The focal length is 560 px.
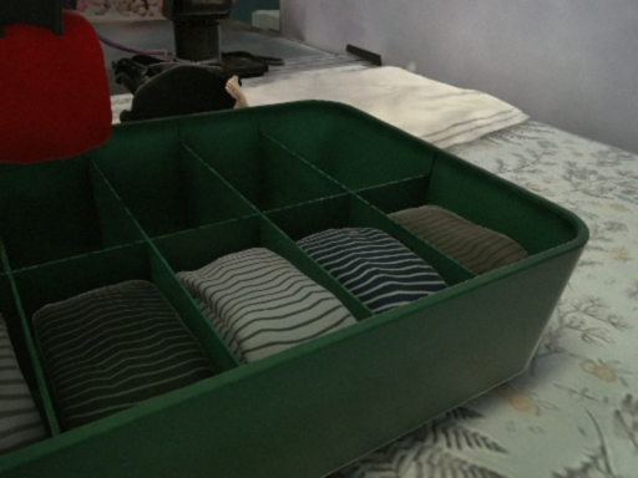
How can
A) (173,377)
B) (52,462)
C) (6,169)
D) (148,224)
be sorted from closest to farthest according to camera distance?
(52,462) → (173,377) → (6,169) → (148,224)

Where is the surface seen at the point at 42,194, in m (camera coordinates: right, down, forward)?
(-0.168, -0.027, 0.340)

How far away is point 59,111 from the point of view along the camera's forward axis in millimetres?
226

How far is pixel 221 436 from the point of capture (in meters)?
0.177

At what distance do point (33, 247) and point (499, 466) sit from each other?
0.293 metres

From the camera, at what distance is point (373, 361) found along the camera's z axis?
0.668 feet

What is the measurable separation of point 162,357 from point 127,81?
0.450 m

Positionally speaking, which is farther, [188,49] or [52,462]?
[188,49]

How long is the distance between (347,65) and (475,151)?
1.338ft

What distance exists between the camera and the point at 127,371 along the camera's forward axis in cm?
19.8

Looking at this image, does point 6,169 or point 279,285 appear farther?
point 6,169

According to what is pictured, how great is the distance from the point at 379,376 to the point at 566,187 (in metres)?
0.386

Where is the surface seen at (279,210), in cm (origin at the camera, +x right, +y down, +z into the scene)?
(-2.1, -1.5, 29.9)

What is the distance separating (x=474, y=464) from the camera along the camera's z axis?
0.811 ft

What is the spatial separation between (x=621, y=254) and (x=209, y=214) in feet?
0.996

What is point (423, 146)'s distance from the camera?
1.154 ft

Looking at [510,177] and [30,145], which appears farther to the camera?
[510,177]

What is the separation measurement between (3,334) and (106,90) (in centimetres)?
10.6

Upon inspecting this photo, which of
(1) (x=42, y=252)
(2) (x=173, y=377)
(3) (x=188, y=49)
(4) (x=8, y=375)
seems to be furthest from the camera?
(3) (x=188, y=49)

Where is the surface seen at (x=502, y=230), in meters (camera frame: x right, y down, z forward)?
(0.104, -0.005, 0.314)

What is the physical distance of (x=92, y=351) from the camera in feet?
0.676

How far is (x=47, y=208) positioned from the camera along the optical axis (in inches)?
13.56

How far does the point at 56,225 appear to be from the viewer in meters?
0.351
